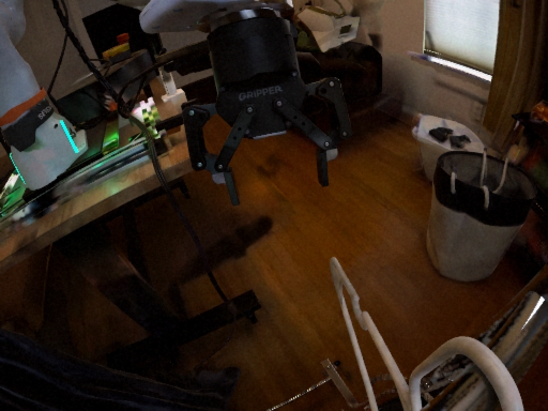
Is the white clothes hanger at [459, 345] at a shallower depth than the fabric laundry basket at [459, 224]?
yes

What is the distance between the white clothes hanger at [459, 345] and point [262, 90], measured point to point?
0.222 meters

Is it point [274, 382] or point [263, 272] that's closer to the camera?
point [274, 382]

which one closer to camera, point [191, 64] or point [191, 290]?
point [191, 64]

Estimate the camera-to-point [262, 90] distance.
0.221 meters

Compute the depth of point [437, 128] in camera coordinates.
1.234 meters

